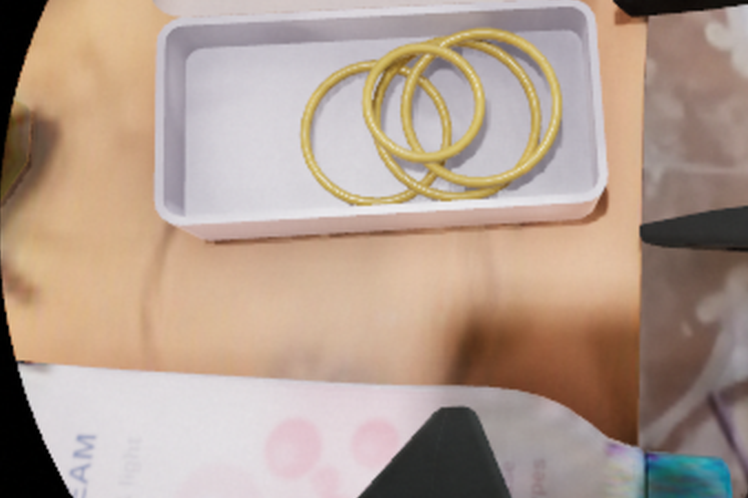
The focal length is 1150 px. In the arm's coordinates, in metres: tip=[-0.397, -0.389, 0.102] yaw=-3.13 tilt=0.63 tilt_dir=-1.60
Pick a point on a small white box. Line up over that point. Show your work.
Small white box: pixel (383, 158)
Going straight down, the gripper lands at: (473, 428)
Error right in the image ≈ -0.017 m
Error up in the image ≈ 0.051 m
Image right, in the arm's axes = (cos(yaw), sin(yaw)) = (cos(-3.13), sin(-3.13)) = (-1.000, -0.012)
Image up, in the arm's axes = (-sin(yaw), cos(yaw)) = (0.012, -1.000)
Move = error right × image right + error up × image up = -0.017 × (-1.000, -0.012) + 0.051 × (0.012, -1.000) = (0.018, -0.051) m
Goal = tip + move = (-0.397, -0.389) + (0.018, -0.051) = (-0.379, -0.440) m
Distance to move = √(0.018² + (-0.051)²) = 0.054 m
Already lined up (within 0.02 m)? 0.054 ≥ 0.02, so no
